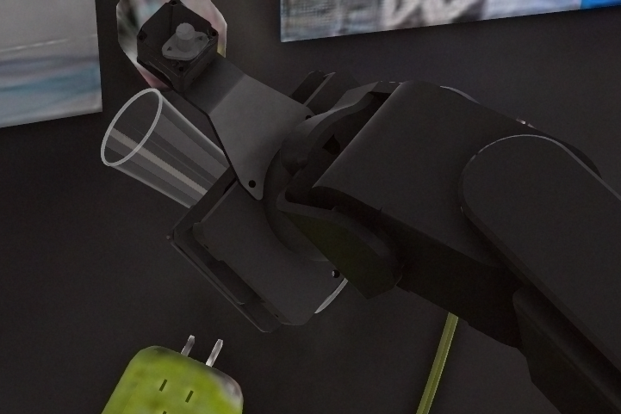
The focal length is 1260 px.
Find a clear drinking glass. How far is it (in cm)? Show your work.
Position in the image: (183, 165)
Edge pixels: (136, 179), (190, 122)
Apparent span = √((190 - 136)² + (179 - 122)²) = 79 px
Actual span ≈ 4.0 cm
Distance from the camera = focal length × actual span / apparent span = 1260 × 4.0 / 79 = 63.8 cm
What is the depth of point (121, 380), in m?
0.570
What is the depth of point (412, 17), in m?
0.740
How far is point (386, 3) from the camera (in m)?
0.728
